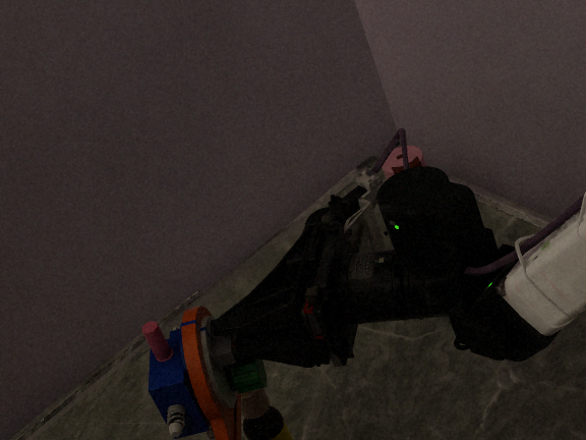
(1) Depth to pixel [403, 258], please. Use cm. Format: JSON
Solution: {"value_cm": 117}
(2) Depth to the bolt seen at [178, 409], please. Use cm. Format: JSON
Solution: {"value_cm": 122}
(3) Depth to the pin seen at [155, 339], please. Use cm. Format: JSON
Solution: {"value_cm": 122}
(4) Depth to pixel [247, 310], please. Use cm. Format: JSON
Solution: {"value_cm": 123}
